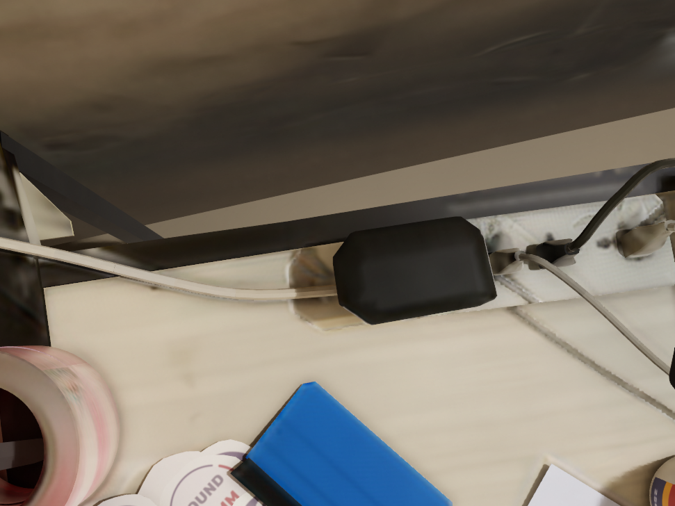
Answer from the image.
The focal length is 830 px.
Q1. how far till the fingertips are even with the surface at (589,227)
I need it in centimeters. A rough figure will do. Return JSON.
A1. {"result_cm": 38}

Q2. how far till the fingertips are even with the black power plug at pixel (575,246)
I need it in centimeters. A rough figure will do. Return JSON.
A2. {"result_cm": 38}

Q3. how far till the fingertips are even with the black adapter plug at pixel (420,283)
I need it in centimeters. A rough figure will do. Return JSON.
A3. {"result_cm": 38}

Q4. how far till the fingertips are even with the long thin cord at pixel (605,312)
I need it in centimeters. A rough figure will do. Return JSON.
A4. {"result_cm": 37}

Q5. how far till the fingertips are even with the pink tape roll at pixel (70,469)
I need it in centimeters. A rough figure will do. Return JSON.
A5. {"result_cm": 30}

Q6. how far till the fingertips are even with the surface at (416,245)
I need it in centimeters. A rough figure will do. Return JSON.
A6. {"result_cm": 39}

